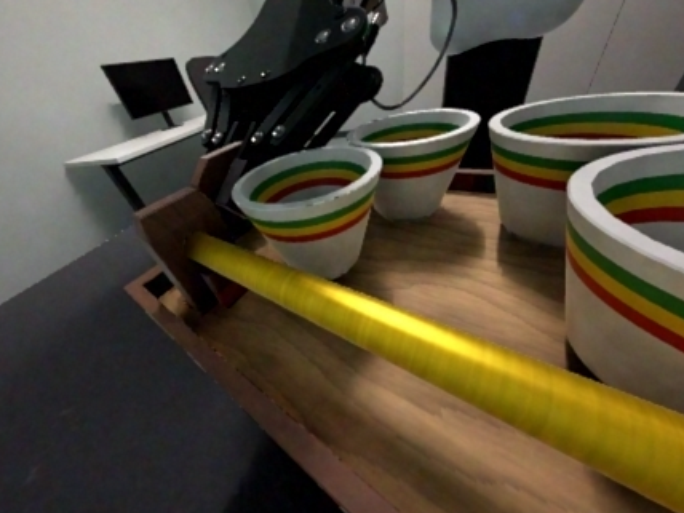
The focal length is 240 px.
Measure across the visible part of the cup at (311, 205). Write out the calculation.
True size ≈ 3.6 cm
Endpoints: (235, 186), (367, 219)
Size in the image = √((367 − 235)² + (219 − 186)²) = 136 px
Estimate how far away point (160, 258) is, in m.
0.06
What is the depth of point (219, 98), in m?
0.12
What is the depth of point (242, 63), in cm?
10.8
